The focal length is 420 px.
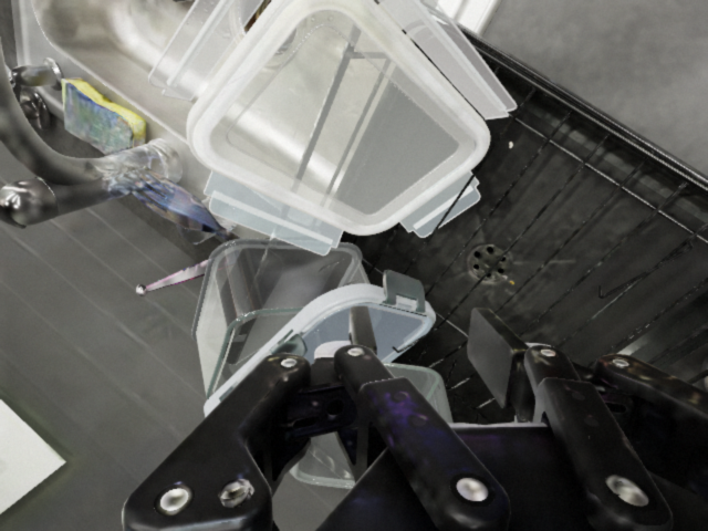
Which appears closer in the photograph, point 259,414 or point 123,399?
point 259,414

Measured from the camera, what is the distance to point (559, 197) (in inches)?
12.27

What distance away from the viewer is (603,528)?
0.066 metres

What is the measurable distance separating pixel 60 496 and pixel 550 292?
44.3cm

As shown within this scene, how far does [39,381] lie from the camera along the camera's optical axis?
40.9 centimetres

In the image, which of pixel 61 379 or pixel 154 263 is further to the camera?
pixel 154 263

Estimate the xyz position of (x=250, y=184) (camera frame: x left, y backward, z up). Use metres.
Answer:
(0.067, -0.273, 0.053)

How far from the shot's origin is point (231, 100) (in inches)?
8.68

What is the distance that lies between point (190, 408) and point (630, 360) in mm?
431

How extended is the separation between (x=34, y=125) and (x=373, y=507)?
0.787 m

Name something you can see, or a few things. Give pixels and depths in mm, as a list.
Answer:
- tap spout (16, 141): 354 mm
- food container lid (339, 148): 271 mm

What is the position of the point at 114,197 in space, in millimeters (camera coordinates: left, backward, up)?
(266, -467, 75)

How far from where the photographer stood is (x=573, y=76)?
0.991 feet

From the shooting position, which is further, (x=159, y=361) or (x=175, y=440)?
(x=159, y=361)

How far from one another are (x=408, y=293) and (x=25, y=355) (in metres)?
0.386

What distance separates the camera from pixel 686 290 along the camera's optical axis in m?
0.298

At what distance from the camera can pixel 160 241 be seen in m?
0.598

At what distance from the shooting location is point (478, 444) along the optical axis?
87mm
